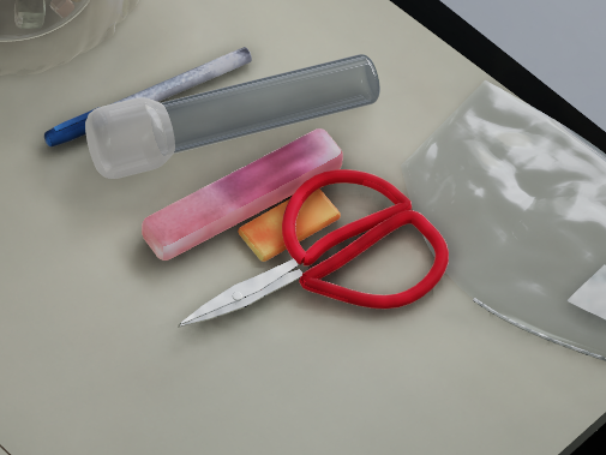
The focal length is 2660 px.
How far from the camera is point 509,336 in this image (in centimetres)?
161.0

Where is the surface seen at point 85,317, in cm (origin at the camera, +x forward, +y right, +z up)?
(160.2, -13.1, -5.4)

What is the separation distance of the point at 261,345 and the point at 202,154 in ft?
0.470

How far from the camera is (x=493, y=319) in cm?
161.6

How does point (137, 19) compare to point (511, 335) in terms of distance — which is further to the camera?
point (137, 19)

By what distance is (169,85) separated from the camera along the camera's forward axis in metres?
1.686

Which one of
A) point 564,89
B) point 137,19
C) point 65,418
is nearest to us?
point 65,418

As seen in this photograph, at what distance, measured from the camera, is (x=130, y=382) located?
62.17 inches

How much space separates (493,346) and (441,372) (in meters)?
0.038

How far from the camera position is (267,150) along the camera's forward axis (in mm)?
1676

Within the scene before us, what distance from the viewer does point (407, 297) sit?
5.288 feet

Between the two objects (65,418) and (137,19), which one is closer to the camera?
(65,418)

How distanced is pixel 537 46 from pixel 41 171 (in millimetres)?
631

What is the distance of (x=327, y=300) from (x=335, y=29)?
207 millimetres

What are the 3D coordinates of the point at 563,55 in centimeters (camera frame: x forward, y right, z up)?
(216.4, 21.2, 14.0)

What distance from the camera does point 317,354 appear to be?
1.596 m

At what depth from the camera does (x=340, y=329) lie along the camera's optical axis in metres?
1.607
